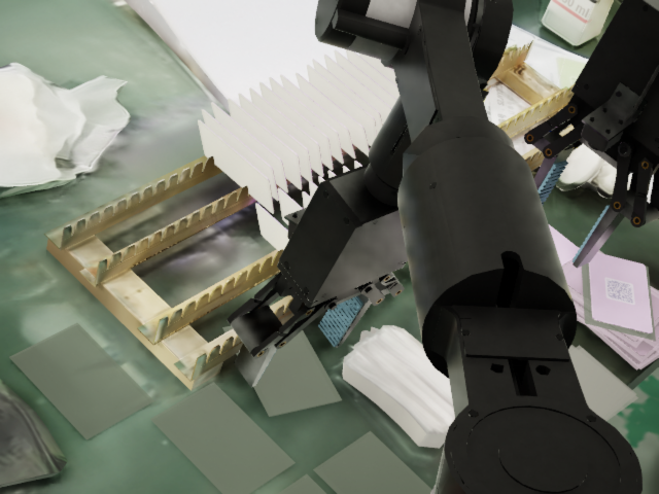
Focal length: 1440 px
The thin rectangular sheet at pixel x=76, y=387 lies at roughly 105.1cm from the camera.
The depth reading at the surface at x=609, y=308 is 122.8cm.
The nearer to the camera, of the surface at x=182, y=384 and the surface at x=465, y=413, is the surface at x=465, y=413.
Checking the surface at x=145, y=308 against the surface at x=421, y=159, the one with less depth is the surface at x=421, y=159.
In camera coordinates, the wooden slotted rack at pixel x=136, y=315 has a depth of 109.3cm.
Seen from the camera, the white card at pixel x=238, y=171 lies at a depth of 118.3cm.
